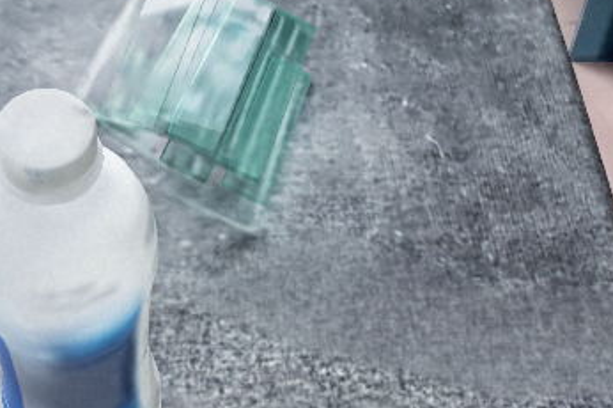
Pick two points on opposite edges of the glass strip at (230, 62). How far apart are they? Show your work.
Physical size ≈ 2.9 cm
Edges: (196, 48), (249, 71)
Apparent size = √((249 − 196)² + (71 − 48)²) = 58 px
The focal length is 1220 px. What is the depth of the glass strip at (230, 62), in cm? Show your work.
Distance = focal length × physical size / apparent size = 1220 × 2.9 / 58 = 61.0 cm
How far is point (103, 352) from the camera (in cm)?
39.0
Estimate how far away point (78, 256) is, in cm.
34.7
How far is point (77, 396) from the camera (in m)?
0.413
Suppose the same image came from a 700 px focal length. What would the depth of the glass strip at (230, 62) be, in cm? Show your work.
Distance = focal length × physical size / apparent size = 700 × 2.9 / 58 = 35.0 cm
